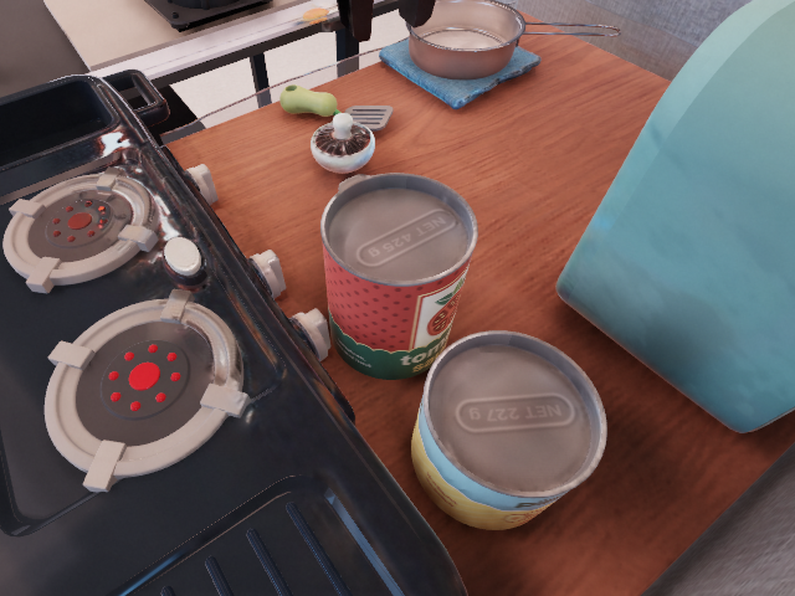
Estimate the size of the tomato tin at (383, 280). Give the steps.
Real span: about 10.0 cm
Edge pixels: (357, 371), (415, 175)
Apparent span = sqrt((415 - 357)^2 + (371 - 175)^2) = 204 px
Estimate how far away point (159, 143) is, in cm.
71.5
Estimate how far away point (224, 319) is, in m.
0.224
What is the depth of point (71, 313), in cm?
23.0
